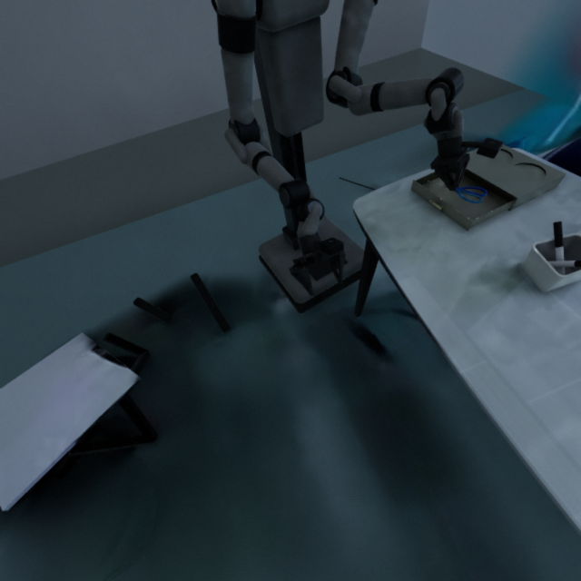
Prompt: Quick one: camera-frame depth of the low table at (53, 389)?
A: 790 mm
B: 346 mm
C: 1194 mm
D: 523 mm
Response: C

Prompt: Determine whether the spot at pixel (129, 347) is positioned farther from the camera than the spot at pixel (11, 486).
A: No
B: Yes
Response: B

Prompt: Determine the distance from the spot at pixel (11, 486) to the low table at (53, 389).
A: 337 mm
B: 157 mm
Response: A

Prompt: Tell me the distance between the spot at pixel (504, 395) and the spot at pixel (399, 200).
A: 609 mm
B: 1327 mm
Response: A

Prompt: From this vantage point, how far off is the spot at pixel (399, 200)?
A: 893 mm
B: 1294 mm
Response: A

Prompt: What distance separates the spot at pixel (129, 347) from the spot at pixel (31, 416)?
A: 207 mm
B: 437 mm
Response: B

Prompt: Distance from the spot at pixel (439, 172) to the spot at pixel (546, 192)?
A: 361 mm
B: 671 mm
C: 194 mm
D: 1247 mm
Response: A

